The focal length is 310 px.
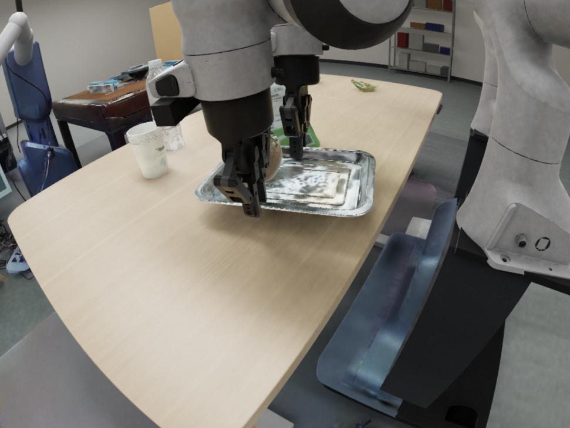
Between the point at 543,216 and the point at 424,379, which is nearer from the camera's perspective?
the point at 543,216

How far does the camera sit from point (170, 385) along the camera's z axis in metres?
0.243

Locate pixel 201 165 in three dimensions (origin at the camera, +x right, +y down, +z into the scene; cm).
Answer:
(-17.2, -10.0, 60.7)

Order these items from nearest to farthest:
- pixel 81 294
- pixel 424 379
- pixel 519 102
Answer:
1. pixel 519 102
2. pixel 81 294
3. pixel 424 379

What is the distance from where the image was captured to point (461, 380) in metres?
0.786

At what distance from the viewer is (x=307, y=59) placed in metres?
0.420

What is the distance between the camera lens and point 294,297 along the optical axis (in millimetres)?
330

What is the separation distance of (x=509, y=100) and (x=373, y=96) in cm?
78.5

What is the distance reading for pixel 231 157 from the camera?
31.1cm

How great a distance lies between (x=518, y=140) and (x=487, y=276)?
0.195m

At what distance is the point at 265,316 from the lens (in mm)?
311

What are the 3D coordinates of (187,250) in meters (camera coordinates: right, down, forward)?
(-0.132, 0.050, 0.399)

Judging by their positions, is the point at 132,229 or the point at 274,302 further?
the point at 132,229

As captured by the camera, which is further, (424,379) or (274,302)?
(424,379)

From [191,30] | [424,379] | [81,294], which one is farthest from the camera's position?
[424,379]

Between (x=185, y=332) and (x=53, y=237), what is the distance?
340 mm

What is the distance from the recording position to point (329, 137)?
0.695 m

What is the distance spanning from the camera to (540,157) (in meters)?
0.264

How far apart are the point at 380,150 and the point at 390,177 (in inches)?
4.70

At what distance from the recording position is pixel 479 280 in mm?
376

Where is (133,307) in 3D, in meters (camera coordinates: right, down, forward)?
(-0.177, 0.112, 0.318)

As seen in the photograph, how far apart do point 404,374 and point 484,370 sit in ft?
1.596

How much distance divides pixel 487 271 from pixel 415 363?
299mm
